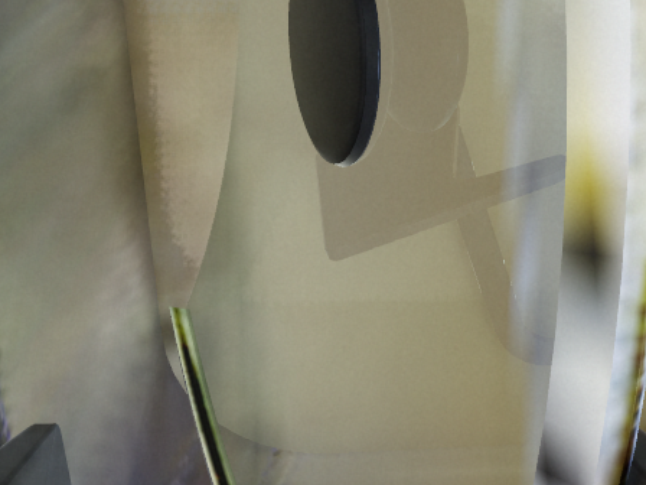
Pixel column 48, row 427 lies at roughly 11.0 cm from the camera.
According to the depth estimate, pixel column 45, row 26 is 21.5 cm from the camera.
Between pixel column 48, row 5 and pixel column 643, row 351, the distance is 16.7 cm.
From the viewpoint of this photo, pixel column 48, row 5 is 21.7 cm away.
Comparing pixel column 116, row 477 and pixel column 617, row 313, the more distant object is pixel column 116, row 477.
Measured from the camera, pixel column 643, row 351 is 8.8 cm away.
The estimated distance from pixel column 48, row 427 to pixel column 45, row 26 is 12.8 cm.
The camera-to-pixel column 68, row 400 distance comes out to 23.5 cm.
